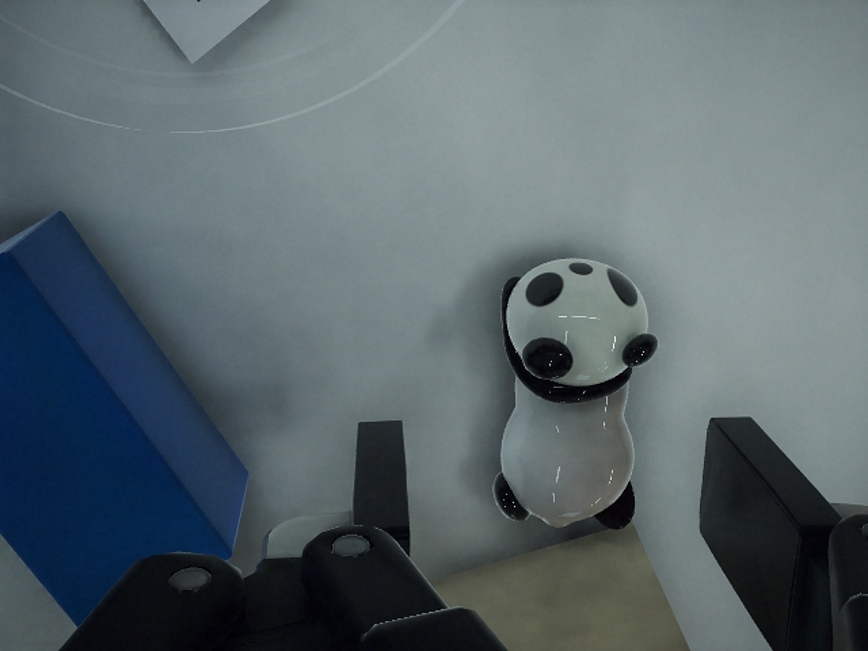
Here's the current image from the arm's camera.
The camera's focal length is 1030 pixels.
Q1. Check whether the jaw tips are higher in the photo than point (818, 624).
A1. Yes.

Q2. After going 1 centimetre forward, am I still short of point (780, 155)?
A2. Yes.

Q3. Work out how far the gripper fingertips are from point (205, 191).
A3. Roughly 7.5 centimetres.

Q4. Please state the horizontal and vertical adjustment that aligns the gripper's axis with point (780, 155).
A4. 4.3 centimetres to the right / 4.8 centimetres up.

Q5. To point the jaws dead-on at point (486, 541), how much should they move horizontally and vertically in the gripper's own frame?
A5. 0.8 centimetres to the left / 2.9 centimetres down.

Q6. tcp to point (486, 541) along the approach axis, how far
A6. Roughly 2.5 centimetres.

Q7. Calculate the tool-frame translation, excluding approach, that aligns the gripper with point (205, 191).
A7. 5.8 centimetres to the left / 4.2 centimetres up.

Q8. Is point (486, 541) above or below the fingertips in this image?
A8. Below.

